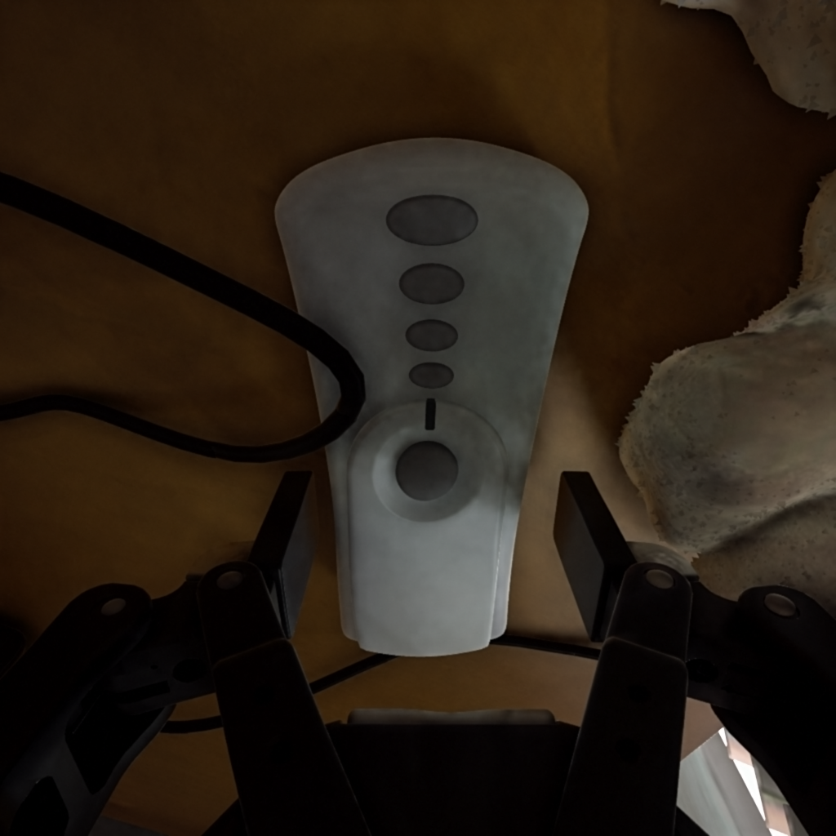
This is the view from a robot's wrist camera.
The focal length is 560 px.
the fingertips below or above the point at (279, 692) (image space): above
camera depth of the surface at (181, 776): 222 mm
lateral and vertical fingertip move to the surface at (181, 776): 99 mm left / 142 mm down
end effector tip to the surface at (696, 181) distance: 97 mm
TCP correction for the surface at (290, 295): 36 mm left / 51 mm up
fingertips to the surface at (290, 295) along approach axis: 9 mm
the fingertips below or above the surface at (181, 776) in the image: above
